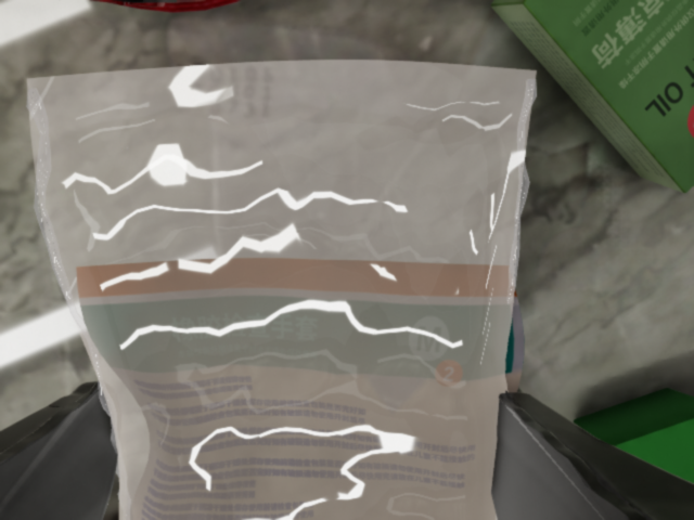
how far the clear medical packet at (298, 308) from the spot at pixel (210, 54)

6.6 centimeters

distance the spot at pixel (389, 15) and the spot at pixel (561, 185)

6.4 centimeters

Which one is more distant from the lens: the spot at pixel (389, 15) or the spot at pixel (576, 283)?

The spot at pixel (576, 283)

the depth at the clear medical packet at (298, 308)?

11.9 centimeters

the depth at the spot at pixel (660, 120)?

15.0 centimeters

